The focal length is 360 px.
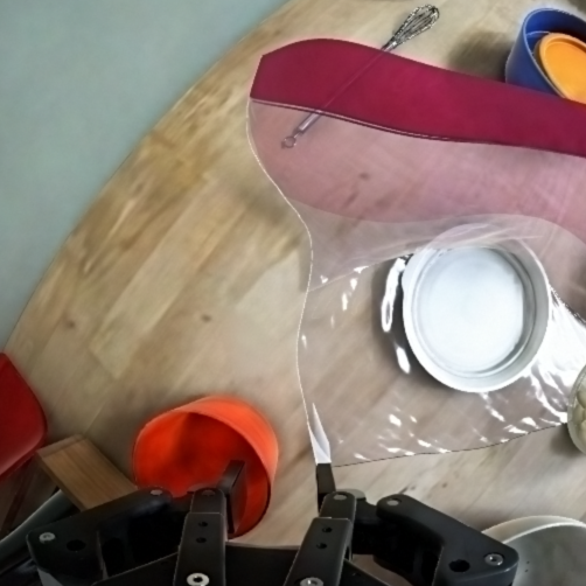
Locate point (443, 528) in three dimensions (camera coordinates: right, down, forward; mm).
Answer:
(44, 71, 87)

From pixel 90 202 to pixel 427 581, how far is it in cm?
29.8

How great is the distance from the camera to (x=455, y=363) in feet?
0.642

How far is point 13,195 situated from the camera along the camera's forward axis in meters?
0.173

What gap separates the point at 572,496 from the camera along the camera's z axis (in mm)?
181

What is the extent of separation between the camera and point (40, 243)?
220 millimetres

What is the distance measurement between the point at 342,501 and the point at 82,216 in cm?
24.7

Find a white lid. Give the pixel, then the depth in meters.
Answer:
(480,318), 0.195 meters

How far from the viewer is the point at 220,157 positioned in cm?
22.5

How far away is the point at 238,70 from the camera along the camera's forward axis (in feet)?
0.754

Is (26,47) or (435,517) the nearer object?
(435,517)

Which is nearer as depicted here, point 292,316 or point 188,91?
point 292,316

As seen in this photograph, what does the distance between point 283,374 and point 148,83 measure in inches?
8.42

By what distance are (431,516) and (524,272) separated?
15.9 centimetres

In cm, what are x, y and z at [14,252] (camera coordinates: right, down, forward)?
(-19.4, -2.6, 20.1)

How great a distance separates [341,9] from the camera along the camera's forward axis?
226 mm

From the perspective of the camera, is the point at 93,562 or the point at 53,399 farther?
the point at 53,399

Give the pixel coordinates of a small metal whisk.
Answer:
(388,47)

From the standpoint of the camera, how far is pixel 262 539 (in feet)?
0.669
